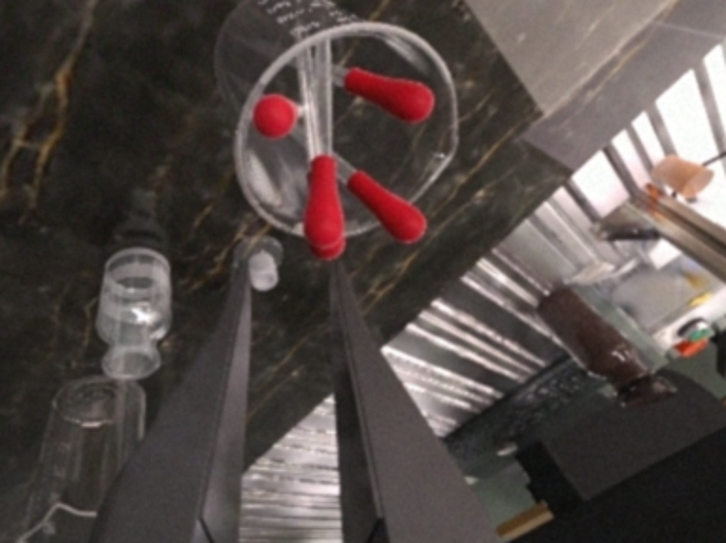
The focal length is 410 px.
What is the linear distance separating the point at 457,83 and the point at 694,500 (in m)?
0.726

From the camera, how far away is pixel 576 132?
34.9 cm

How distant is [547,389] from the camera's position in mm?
661

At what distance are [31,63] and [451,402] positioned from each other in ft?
2.037

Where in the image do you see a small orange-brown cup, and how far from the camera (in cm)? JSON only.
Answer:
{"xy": [679, 174], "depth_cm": 40.2}

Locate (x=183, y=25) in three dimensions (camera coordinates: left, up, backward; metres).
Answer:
(0.093, 0.128, -0.181)

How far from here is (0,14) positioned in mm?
146

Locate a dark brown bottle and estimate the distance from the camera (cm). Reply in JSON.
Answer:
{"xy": [576, 315], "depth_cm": 49.0}

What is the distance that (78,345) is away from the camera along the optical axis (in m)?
0.301

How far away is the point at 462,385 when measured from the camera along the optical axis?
2.000 ft

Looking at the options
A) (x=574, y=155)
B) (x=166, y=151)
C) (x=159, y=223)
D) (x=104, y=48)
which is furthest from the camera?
(x=574, y=155)

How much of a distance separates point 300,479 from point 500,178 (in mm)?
535

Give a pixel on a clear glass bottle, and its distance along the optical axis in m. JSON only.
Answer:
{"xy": [127, 270], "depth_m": 0.242}

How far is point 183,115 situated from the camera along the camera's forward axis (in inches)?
8.36

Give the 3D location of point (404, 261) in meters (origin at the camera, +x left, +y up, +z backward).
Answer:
(-0.031, 0.014, -0.380)

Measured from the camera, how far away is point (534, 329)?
0.566 metres

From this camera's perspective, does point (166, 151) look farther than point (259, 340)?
No

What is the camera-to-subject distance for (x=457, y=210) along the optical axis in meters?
0.360

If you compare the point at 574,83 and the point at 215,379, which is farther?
the point at 574,83

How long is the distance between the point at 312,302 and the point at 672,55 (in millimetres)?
336

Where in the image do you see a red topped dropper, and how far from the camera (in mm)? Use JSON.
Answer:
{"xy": [321, 200], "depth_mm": 139}
